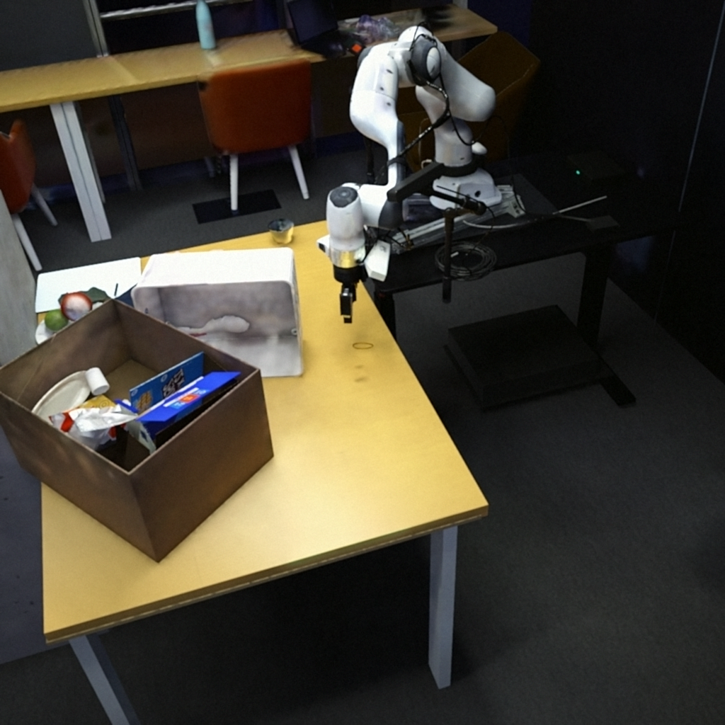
Q1. Depth to the large plastic box seen at (167, 278), please.
A1. 1.91 metres

Q2. Work out how far pixel (646, 87) is from the camera's viewpoint.
A2. 3.00 metres

Q3. I'm wondering how far pixel (390, 547) is from the large plastic box seen at (167, 278).
A3. 1.13 metres

Q4. Could you estimate how far pixel (242, 78) is from the camera?
A4. 3.64 metres

Q5. How far away from the viewer does pixel (207, 398) sit?
A5. 1.83 metres

Q6. Pixel (706, 105) or pixel (156, 400), which one's closer?
A6. pixel (156, 400)

Q7. please estimate depth for pixel (390, 547)
A7. 2.53 metres

